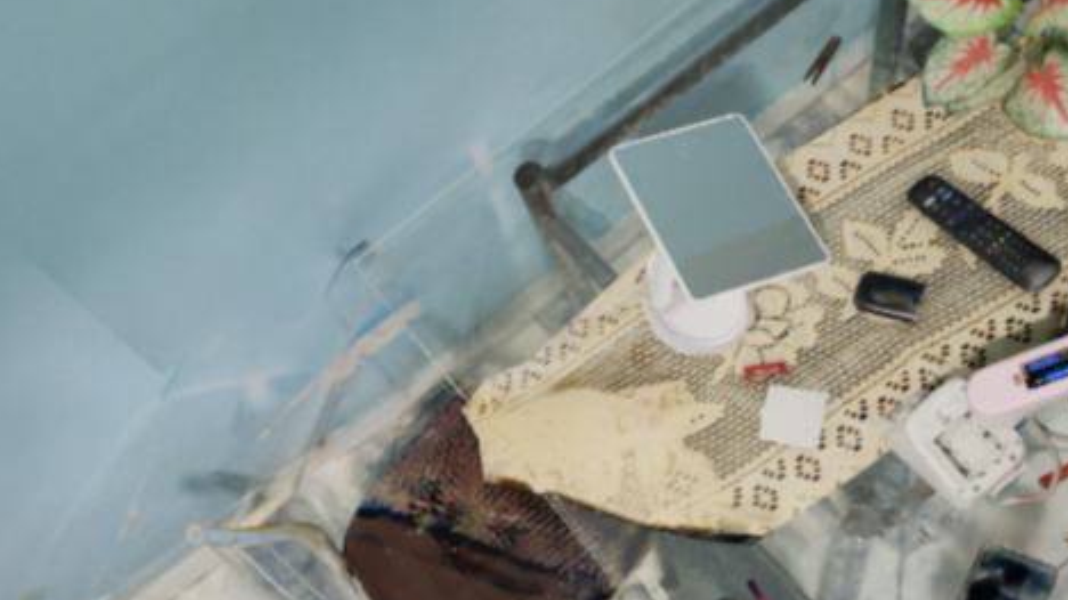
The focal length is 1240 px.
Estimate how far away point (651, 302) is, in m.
1.532
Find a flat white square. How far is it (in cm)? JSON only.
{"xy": [799, 414], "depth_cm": 144.8}
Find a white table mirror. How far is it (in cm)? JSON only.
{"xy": [738, 217], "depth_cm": 134.1}
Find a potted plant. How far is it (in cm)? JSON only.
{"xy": [961, 76], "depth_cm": 138.2}
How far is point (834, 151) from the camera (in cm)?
154.7
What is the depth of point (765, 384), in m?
1.475
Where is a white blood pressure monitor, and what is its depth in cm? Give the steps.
Location: (939, 446)
Endpoints: (919, 402), (997, 483)
Size in pixels = √((997 − 919)² + (483 − 402)²) = 112 px
Physical size ≈ 12.1 cm
Distance = focal length × physical size ÷ size in pixels = 1240 × 12.1 ÷ 112 = 134.0 cm
